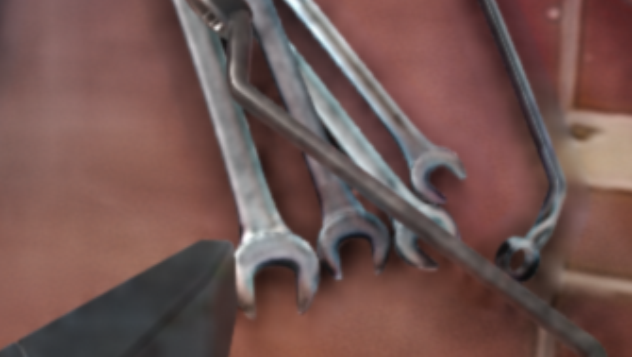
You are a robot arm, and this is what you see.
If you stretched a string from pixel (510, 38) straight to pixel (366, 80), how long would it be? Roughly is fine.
5 cm

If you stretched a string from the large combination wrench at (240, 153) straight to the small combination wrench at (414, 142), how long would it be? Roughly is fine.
6 cm

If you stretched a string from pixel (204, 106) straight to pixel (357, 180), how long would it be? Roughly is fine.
7 cm

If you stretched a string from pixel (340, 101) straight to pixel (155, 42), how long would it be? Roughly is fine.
7 cm

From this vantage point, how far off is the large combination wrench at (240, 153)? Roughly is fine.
32 cm

